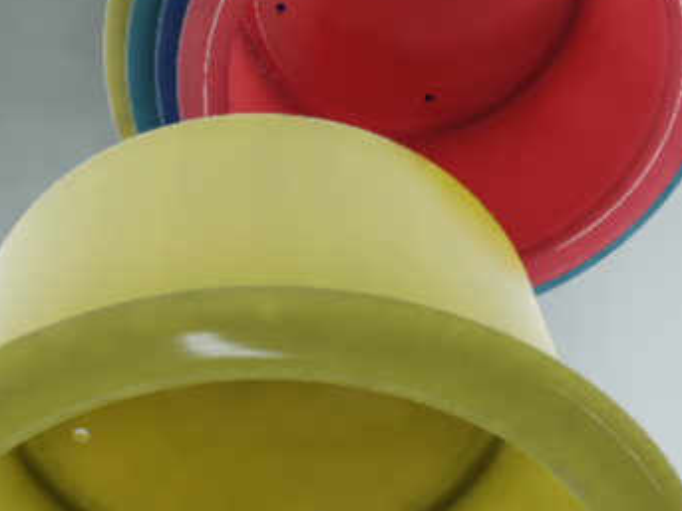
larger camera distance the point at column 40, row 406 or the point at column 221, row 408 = the point at column 221, row 408
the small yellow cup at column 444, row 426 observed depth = 5.4 inches
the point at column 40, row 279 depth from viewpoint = 4.2 inches
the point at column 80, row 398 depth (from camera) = 3.4 inches
